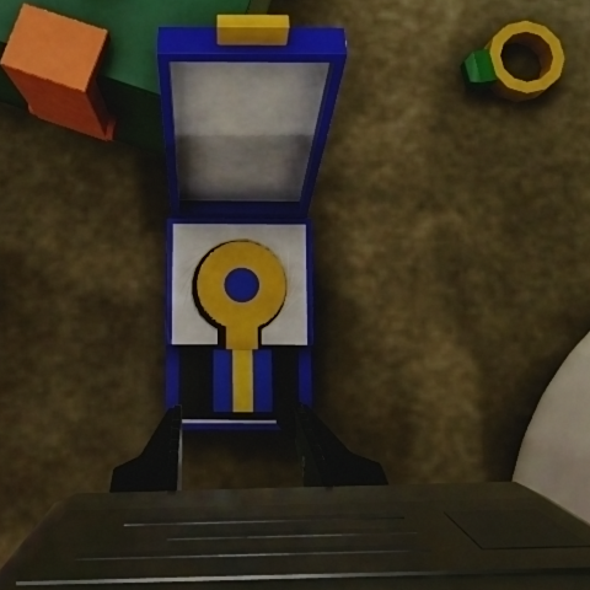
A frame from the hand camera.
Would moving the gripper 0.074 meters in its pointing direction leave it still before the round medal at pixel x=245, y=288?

No.

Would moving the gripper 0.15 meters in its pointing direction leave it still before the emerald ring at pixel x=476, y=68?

No.

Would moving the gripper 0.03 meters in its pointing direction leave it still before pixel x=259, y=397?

No.

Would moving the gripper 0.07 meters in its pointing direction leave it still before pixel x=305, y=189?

No.

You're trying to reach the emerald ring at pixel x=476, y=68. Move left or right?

Right.

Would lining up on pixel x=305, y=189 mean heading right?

Yes.

